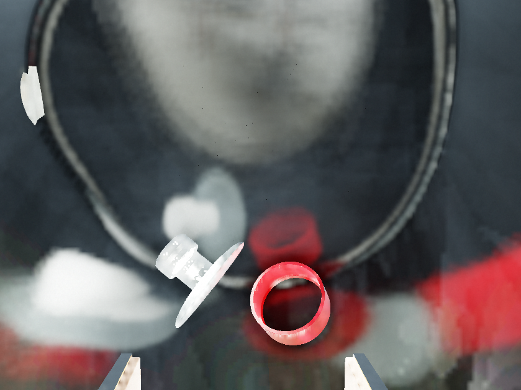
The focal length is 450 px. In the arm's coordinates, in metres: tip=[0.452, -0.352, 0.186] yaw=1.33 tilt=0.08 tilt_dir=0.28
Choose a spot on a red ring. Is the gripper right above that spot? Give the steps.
Red ring: at (261, 294)
Where the gripper would land: (234, 254)
Gap right in the image: about 0.021 m
Gap up in the image: about -0.045 m
Image right, in the arm's axes = (cos(yaw), sin(yaw)) = (cos(1.33), sin(1.33)) = (0.238, 0.971)
Image up, in the arm's axes = (-sin(yaw), cos(yaw)) = (-0.971, 0.238)
Move = gap right * image right + gap up * image up = 0.021 * (0.238, 0.971) + (-0.045) * (-0.971, 0.238) = (0.049, 0.010) m
Goal = tip + move = (0.452, -0.352) + (0.049, 0.010) = (0.501, -0.342) m
Length of the move = sqrt(0.049^2 + 0.010^2) = 0.050 m
Lined up (within 0.02 m)? 0.050 >= 0.02, so no
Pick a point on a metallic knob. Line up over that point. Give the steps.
Metallic knob: at (177, 253)
Where the gripper would land: (234, 254)
Gap right in the image: about -0.036 m
Gap up in the image: about -0.002 m
Image right, in the arm's axes = (cos(yaw), sin(yaw)) = (cos(1.33), sin(1.33)) = (0.238, 0.971)
Image up, in the arm's axes = (-sin(yaw), cos(yaw)) = (-0.971, 0.238)
Move = gap right * image right + gap up * image up = -0.036 * (0.238, 0.971) + (-0.002) * (-0.971, 0.238) = (-0.007, -0.035) m
Goal = tip + move = (0.452, -0.352) + (-0.007, -0.035) = (0.445, -0.387) m
Length of the move = sqrt((-0.007)^2 + (-0.035)^2) = 0.036 m
Already lined up (within 0.02 m)? 0.036 >= 0.02, so no
